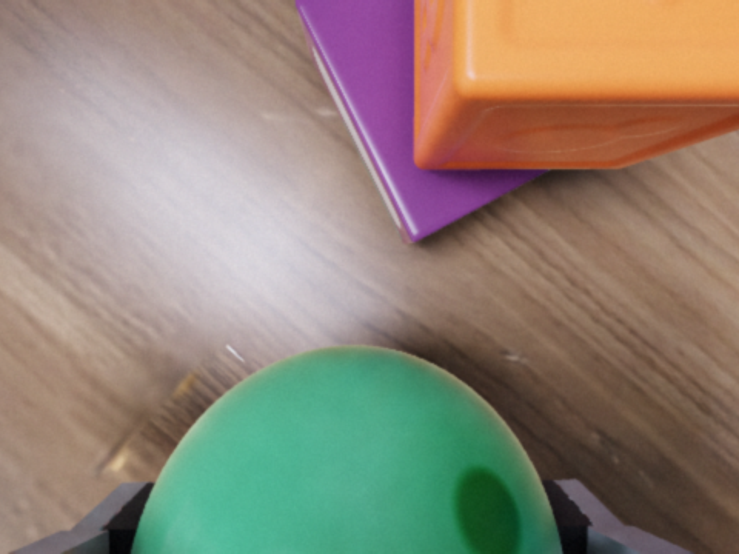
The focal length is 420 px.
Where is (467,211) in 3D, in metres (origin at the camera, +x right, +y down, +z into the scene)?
(0.026, -0.017, 0.109)

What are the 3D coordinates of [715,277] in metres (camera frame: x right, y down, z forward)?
(0.120, 0.000, 0.143)

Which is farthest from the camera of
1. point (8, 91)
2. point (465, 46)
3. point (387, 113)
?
point (8, 91)

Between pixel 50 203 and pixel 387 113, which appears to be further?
pixel 50 203

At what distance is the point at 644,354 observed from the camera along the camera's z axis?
144mm

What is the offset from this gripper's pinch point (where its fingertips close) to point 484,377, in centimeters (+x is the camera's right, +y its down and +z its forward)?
(4.3, -1.4, 5.7)

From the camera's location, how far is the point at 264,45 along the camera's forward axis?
13.7 cm

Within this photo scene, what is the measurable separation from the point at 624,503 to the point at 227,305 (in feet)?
0.51

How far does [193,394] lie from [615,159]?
0.470 ft

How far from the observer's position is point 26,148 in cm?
13.7

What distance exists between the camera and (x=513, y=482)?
57mm

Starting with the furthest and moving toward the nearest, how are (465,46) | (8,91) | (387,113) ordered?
(8,91), (387,113), (465,46)

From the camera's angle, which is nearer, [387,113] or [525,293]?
[387,113]

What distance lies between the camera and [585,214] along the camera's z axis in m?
0.14

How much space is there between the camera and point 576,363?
144mm

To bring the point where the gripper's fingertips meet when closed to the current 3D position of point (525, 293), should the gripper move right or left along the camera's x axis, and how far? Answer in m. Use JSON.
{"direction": "right", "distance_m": 0.057}

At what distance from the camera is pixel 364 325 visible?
0.14 m

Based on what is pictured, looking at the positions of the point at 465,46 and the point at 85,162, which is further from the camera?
the point at 85,162

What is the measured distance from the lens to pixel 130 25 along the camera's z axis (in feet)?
0.45

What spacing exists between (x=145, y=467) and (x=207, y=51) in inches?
5.56

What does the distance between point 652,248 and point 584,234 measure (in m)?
0.02

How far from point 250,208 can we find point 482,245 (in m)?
0.08

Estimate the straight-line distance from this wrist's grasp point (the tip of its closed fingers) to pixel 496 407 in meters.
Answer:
0.07

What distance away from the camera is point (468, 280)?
0.14 meters

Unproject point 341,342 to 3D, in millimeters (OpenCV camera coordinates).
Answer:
(-10, 22, 142)

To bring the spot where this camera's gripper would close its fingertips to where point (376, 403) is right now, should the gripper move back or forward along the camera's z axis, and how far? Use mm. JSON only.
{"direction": "back", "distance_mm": 28}

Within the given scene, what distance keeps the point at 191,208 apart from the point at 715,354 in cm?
18.7
